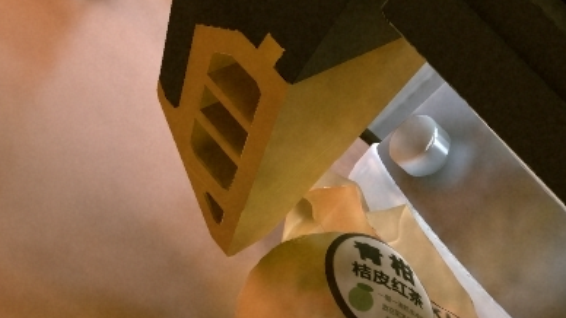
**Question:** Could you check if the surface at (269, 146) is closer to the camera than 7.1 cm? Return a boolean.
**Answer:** False

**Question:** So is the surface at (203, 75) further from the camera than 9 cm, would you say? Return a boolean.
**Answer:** True

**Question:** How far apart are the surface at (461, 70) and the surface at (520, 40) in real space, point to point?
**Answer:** 0.8 cm.

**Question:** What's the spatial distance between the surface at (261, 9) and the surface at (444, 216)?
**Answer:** 22.7 cm.

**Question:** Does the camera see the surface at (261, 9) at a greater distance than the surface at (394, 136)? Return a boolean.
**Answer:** False

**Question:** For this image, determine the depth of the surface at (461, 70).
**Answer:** 12.6 cm.

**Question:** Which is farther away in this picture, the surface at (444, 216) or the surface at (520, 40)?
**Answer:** The surface at (444, 216).

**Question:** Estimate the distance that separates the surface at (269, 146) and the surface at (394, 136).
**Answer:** 21.5 cm.

